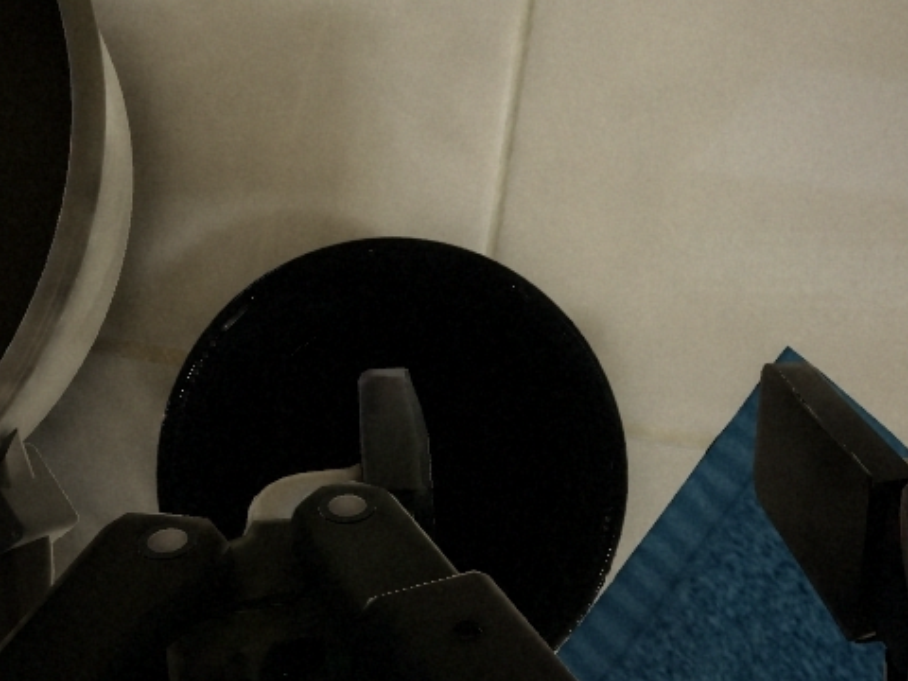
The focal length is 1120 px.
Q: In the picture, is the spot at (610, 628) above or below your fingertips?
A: below
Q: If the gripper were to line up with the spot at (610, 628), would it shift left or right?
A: right
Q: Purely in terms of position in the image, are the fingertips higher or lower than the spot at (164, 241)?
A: lower
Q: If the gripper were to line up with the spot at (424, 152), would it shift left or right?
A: left
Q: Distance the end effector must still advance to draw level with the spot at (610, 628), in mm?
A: approx. 49 millimeters
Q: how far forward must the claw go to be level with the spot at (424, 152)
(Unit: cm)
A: approx. 9.6 centimeters
